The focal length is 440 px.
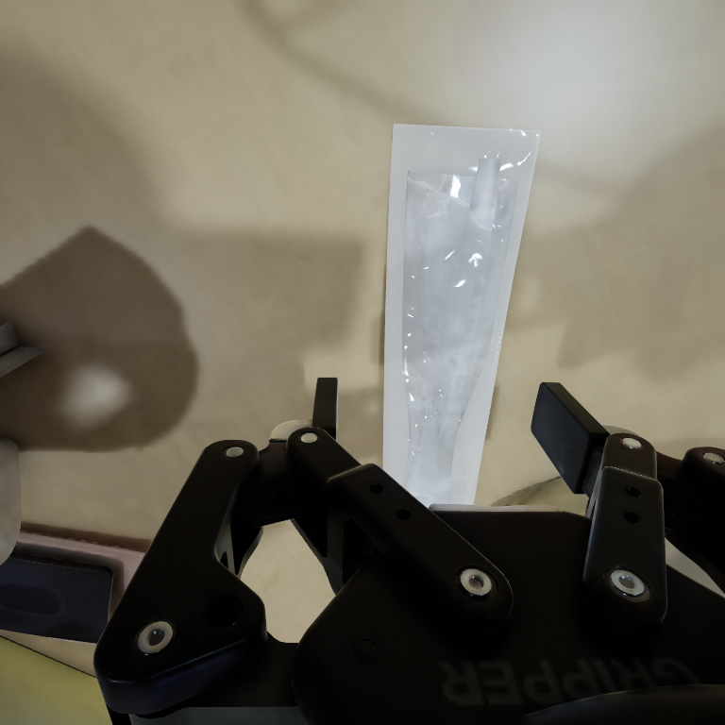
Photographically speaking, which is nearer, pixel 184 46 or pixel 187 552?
pixel 187 552

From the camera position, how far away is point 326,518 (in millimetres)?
120

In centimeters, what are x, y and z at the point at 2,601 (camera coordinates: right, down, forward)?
(-18.2, 12.1, 22.2)

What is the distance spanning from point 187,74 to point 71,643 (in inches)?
11.96

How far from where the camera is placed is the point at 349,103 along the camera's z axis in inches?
6.02

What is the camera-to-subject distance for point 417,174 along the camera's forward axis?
15.9 cm

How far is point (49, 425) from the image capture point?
0.199 metres

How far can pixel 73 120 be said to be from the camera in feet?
0.499

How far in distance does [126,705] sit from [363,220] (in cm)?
15.2

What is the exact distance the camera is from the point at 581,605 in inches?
2.99

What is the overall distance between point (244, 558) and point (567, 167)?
0.557ft

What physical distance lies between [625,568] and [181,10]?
19.2 cm

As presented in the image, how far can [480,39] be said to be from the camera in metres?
0.147

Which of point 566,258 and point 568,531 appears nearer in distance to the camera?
point 568,531

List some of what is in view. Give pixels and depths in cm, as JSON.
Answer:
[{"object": "long white package", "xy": [432, 416], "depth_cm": 18.3}]

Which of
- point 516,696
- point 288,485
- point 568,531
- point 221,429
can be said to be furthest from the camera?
point 221,429

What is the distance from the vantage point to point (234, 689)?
2.66 inches

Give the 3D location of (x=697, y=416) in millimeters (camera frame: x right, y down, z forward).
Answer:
(159, 26, 209)
